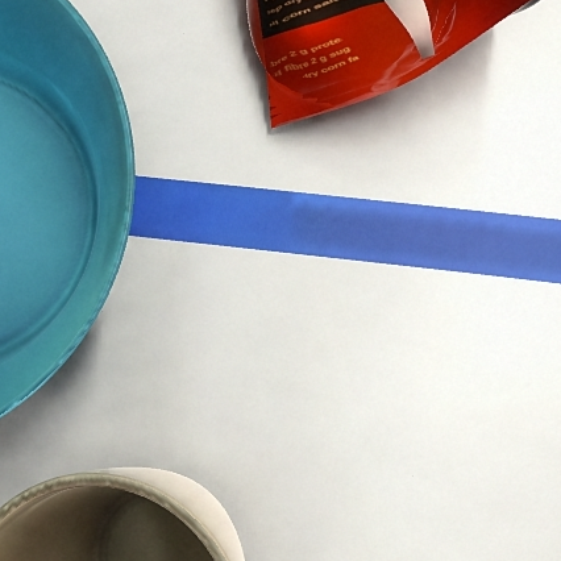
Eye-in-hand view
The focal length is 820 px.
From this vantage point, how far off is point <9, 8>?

275 millimetres

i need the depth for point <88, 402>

309 millimetres

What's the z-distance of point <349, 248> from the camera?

313 millimetres

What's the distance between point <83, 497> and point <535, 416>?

163 millimetres

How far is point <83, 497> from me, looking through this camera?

263 millimetres

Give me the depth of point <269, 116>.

319 millimetres

